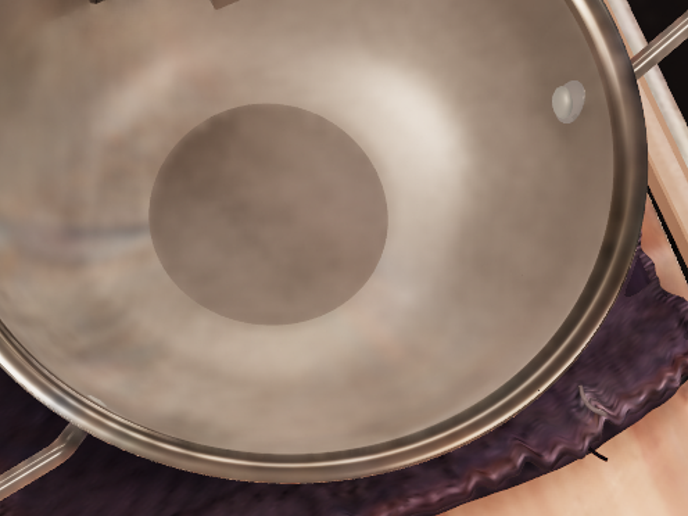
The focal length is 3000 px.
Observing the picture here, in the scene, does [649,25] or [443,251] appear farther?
[649,25]

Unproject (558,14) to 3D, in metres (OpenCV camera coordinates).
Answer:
(0.029, -0.033, 0.407)

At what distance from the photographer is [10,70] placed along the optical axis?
1.355 ft

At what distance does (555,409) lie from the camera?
424 millimetres

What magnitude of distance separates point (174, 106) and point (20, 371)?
0.060 meters

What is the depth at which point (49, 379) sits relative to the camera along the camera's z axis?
384mm

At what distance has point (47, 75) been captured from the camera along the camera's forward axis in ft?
1.374

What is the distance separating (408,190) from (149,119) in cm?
3.8

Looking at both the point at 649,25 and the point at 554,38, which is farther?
the point at 649,25

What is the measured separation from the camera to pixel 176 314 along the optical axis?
41.9cm

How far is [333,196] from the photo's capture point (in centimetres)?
42.5

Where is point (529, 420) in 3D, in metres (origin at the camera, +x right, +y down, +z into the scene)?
(0.026, 0.023, 0.424)

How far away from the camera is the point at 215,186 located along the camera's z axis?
1.395ft

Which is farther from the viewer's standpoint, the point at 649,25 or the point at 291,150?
the point at 649,25

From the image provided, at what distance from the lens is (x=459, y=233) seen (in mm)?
421

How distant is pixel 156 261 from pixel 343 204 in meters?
0.028

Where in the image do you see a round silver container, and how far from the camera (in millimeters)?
(125,157), 425 millimeters
